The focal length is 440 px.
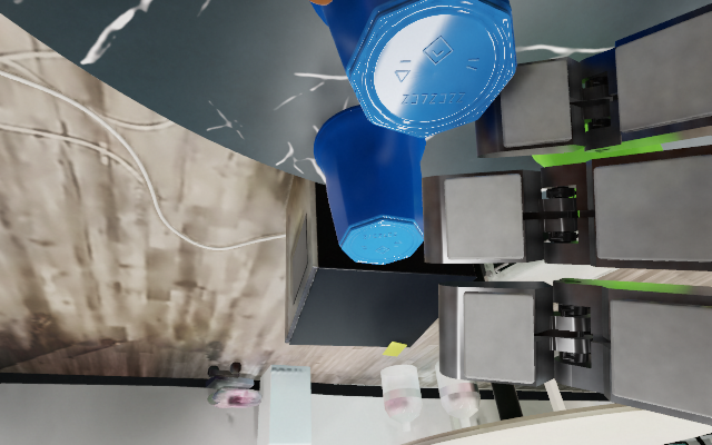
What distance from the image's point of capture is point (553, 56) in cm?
24.7

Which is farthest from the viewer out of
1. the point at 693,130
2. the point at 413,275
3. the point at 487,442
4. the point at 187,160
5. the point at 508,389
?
the point at 508,389

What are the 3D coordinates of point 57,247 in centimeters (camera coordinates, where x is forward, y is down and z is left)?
(157.9, 9.0, 107.7)

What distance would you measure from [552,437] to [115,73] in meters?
1.355

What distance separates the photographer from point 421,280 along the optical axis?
971 millimetres

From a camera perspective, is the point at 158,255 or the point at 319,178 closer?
the point at 319,178

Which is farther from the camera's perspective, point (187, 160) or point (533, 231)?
point (187, 160)

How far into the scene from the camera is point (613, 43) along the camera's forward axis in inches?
9.59

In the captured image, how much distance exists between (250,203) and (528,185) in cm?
138.3

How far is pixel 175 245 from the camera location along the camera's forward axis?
1.626m

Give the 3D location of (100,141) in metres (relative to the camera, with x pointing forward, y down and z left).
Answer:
(1.193, -0.220, 0.695)

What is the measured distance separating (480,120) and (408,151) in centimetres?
10.9

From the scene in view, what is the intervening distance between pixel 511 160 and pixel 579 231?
194 mm

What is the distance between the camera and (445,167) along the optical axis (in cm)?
31.7

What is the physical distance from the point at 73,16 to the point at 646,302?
0.258 m

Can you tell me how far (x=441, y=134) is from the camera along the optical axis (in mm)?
290

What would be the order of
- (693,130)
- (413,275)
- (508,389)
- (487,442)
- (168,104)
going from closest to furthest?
(693,130)
(168,104)
(413,275)
(487,442)
(508,389)

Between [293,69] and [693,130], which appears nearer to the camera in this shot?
[693,130]

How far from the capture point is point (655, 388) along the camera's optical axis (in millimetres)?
111

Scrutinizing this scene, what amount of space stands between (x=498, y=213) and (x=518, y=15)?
0.144m

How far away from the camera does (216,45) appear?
22.6 centimetres

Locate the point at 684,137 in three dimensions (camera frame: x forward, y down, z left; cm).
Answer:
(13.4, -2.6, -10.0)

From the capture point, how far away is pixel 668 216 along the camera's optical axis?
0.366ft
